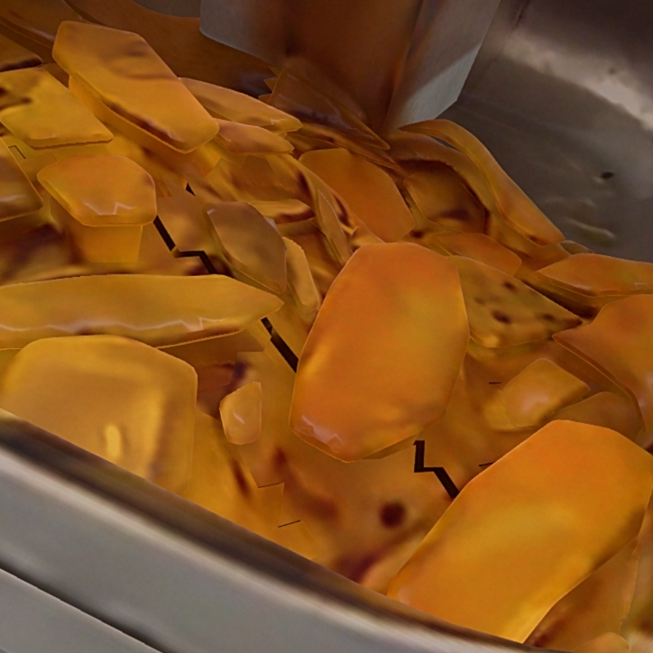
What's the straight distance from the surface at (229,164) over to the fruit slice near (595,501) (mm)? distance from the surface at (229,164) to the fruit slice near (595,501) is roughly 138 mm
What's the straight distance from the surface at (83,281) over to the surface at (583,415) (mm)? distance from the surface at (83,281) to the surface at (583,415) is roughly 172 mm
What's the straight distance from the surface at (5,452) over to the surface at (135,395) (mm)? distance from the surface at (5,452) to the surface at (135,395) is roughly 70 mm
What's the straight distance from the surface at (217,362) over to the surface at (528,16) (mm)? distance from the surface at (217,362) to the surface at (528,16) is roughly 346 mm
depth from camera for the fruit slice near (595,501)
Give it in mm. By my estimate, the fruit slice near (595,501) is 249 mm from the camera.
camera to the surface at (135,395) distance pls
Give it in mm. In this image, the depth of the surface at (135,395) is roughly 188 mm.
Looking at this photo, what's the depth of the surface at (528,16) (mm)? The surface at (528,16) is at a depth of 501 mm.
